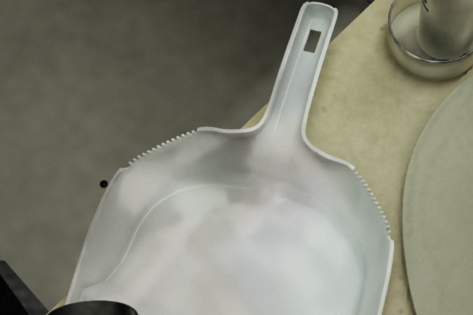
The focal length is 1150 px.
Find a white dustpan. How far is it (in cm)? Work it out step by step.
Pixel: (226, 211)
Edge pixels: (137, 157), (390, 233)
Size in the image = √((390 − 137)² + (233 − 157)²) = 264 px
Real size ≈ 21.8 cm
Depth = focal length × real size / size in the image = 1150 × 21.8 / 264 = 95.0 cm
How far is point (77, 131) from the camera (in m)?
2.047
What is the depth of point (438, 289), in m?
0.924
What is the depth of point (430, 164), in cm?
97.3
